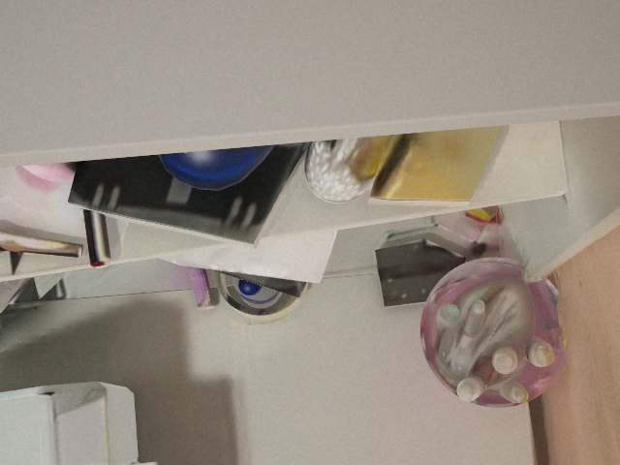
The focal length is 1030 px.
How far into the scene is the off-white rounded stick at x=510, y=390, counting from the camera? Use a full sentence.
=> Measured from the camera, the off-white rounded stick at x=510, y=390 is 0.933 m away.
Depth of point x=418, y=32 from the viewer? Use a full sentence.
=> The range from the camera to point x=418, y=32 is 0.369 m.
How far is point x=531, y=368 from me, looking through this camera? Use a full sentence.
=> The camera sees point x=531, y=368 at a depth of 1.012 m.
